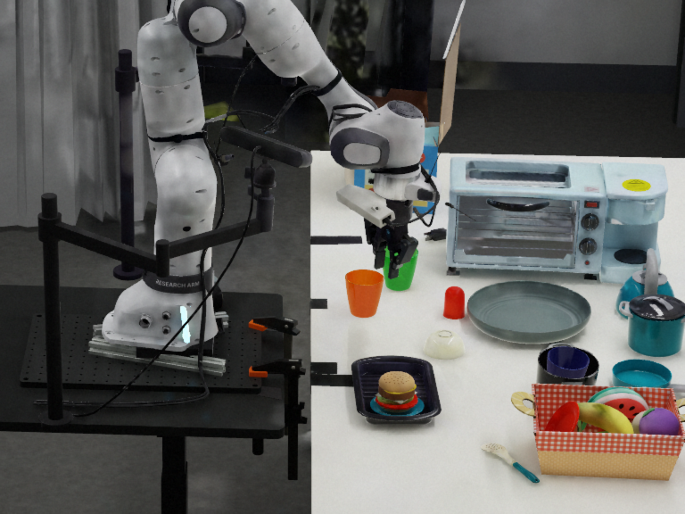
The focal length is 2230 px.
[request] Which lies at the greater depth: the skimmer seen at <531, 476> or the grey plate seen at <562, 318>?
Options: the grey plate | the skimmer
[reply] the grey plate
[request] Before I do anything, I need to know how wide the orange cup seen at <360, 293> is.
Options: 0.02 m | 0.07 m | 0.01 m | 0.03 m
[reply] 0.07 m
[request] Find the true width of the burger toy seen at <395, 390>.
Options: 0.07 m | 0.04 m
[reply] 0.07 m
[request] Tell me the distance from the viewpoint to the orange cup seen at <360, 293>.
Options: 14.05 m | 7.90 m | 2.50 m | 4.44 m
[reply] 4.44 m
